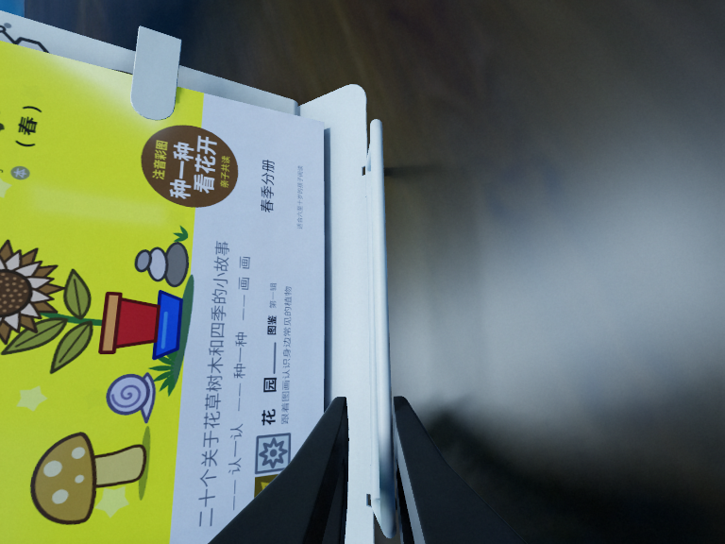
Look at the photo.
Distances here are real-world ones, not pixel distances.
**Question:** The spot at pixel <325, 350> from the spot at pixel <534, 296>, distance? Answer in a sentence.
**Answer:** As the crow flies, the spot at pixel <325, 350> to the spot at pixel <534, 296> is 8.0 centimeters.

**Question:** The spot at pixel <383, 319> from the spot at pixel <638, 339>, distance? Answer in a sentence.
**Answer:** As the crow flies, the spot at pixel <383, 319> to the spot at pixel <638, 339> is 6.9 centimeters.

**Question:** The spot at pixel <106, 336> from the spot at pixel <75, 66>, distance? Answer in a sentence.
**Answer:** As the crow flies, the spot at pixel <106, 336> to the spot at pixel <75, 66> is 9.3 centimeters.

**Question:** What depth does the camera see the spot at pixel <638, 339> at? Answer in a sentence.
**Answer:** Along the camera's viewing axis, the spot at pixel <638, 339> is 10.7 centimeters out.

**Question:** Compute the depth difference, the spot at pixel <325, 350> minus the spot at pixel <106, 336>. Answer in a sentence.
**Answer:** The depth gap between the spot at pixel <106, 336> and the farther spot at pixel <325, 350> is 3.6 centimeters.

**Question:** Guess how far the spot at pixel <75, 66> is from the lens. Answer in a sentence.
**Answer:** From the look of it, the spot at pixel <75, 66> is 13.7 centimeters from the camera.

